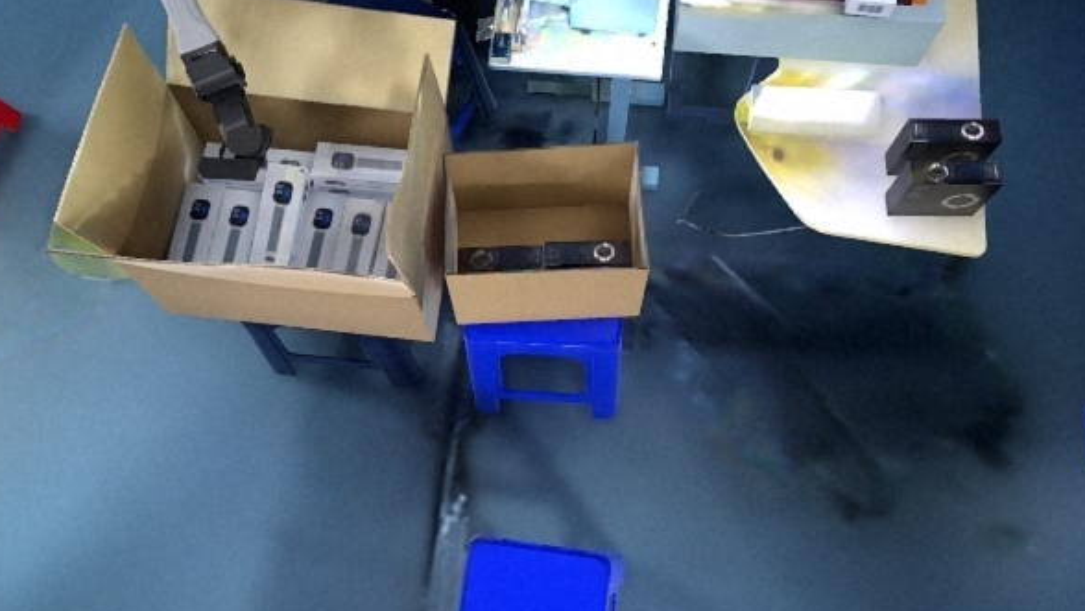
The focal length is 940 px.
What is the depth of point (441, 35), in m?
1.700
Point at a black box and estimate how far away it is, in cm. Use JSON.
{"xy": [940, 178], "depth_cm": 157.3}
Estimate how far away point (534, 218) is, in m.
1.816
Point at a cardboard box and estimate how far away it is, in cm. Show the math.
Location: (521, 179)
Edge pixels: (445, 240), (645, 227)
Span in pixels = √((645 - 445)² + (240 - 227)²) = 200 px
Actual span ≈ 34.6 cm
Depth = focal length × actual span / span in pixels = 940 × 34.6 / 200 = 162.6 cm
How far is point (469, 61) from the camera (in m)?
2.189
